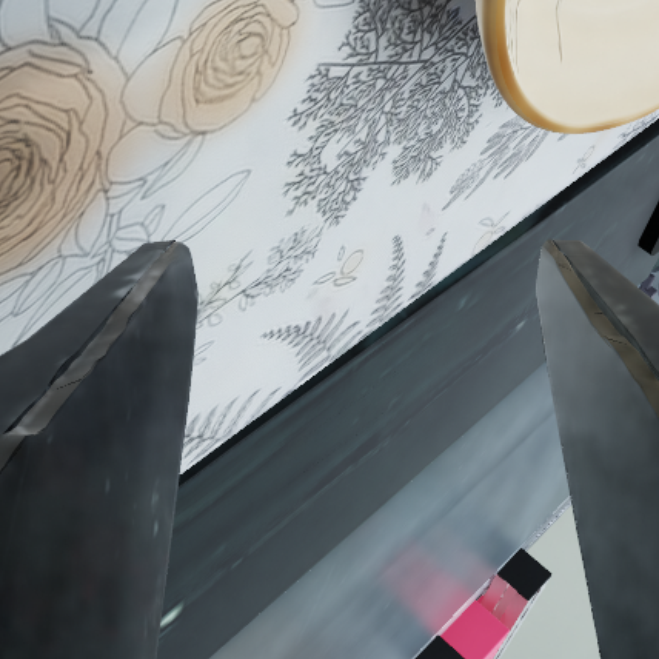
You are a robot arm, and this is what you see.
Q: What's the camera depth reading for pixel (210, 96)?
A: 17.4 cm
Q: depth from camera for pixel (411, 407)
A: 37.3 cm
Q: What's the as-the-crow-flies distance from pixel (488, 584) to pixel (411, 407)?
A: 51.5 cm
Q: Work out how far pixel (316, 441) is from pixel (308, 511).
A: 4.3 cm
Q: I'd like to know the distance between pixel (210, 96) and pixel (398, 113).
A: 6.2 cm
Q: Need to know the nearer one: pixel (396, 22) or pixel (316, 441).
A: pixel (396, 22)
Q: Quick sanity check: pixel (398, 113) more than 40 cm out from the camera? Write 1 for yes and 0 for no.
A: 0
